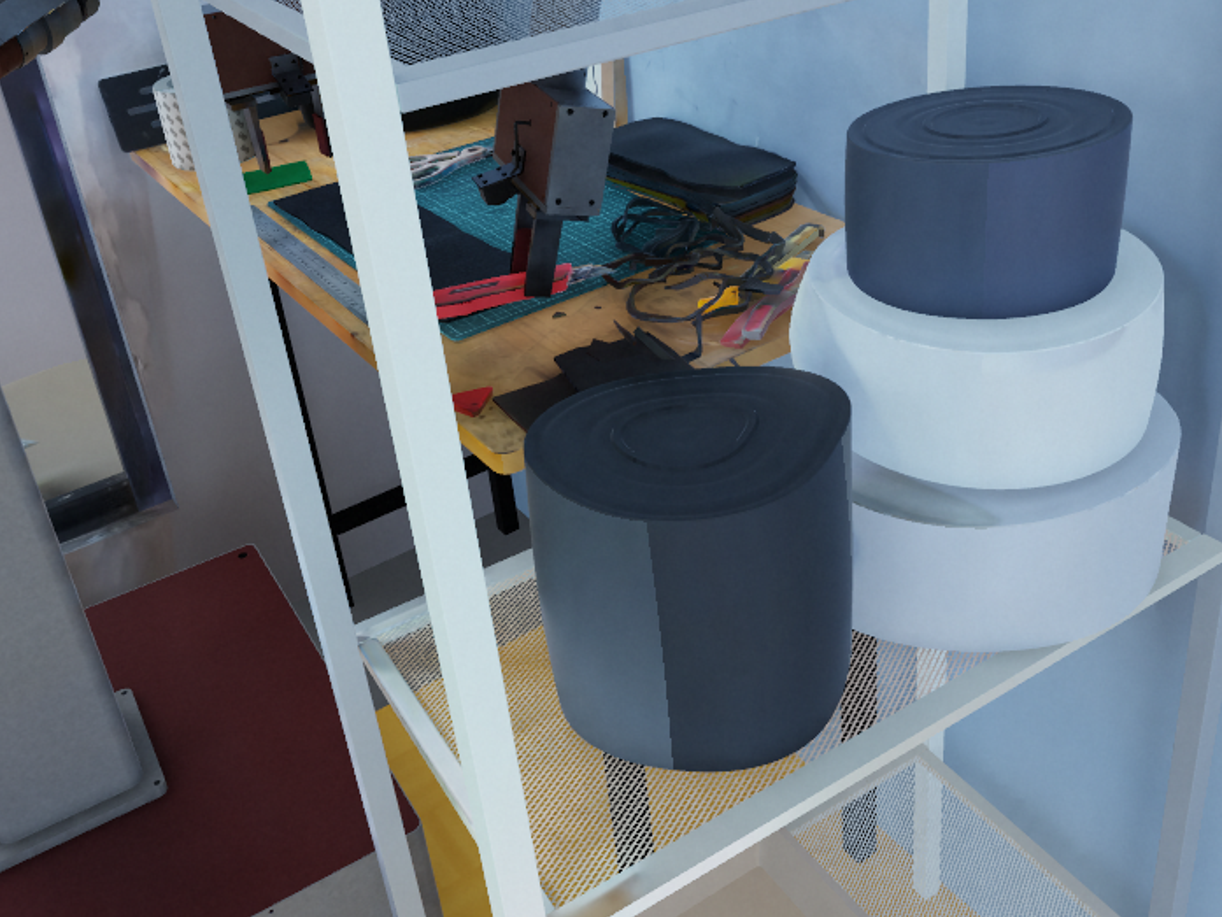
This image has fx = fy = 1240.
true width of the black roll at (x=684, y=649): 0.193 m
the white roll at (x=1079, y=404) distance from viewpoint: 0.781 m
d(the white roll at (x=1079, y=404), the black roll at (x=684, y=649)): 0.294 m
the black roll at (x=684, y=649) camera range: 0.713 m
